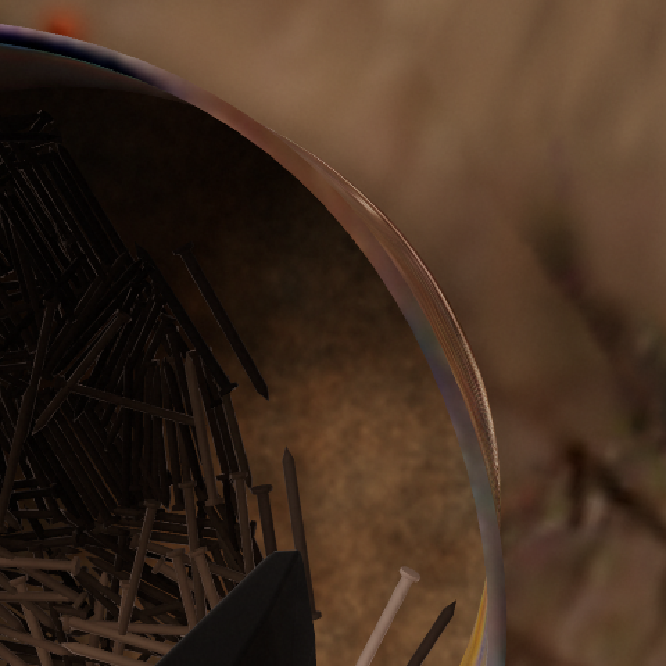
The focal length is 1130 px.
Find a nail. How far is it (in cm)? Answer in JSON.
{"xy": [199, 279], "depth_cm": 14.5}
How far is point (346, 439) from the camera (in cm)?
14.9
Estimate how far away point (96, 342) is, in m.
0.15
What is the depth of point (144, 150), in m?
0.15
